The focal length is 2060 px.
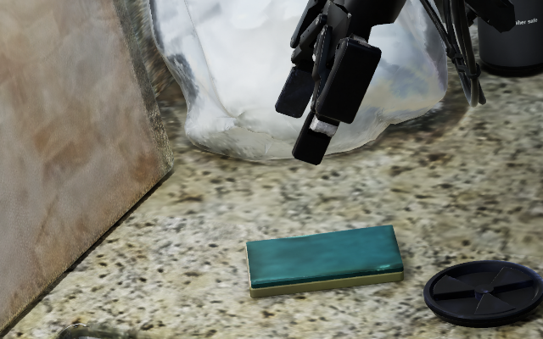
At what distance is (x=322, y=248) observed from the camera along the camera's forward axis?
1608 mm

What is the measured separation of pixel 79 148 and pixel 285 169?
7.98 inches

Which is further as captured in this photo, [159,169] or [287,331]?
[159,169]

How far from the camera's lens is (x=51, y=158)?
163.0 centimetres

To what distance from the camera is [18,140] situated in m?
1.593

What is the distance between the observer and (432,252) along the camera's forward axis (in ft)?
5.292

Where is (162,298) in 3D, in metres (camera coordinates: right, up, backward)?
(-0.084, -0.100, -1.587)

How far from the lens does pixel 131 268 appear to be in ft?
5.377

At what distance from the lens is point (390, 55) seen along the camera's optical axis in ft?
5.695

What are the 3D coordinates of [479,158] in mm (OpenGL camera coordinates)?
(178, 10, -1763)

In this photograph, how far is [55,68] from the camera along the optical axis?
1647 millimetres

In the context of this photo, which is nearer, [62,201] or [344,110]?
[344,110]

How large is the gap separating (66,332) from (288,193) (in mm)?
266

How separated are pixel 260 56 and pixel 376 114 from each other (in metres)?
0.120

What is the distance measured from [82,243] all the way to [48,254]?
0.049 meters

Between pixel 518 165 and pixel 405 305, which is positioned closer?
pixel 405 305

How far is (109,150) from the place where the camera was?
1.705m
